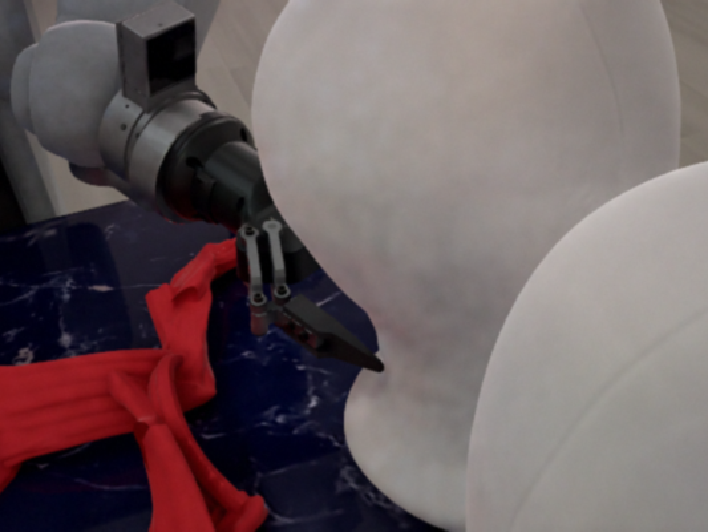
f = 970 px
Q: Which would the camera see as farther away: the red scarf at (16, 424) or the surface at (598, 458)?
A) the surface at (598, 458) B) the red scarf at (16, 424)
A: B
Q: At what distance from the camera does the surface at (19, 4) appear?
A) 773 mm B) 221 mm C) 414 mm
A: A
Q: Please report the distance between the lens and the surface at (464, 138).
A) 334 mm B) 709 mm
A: A
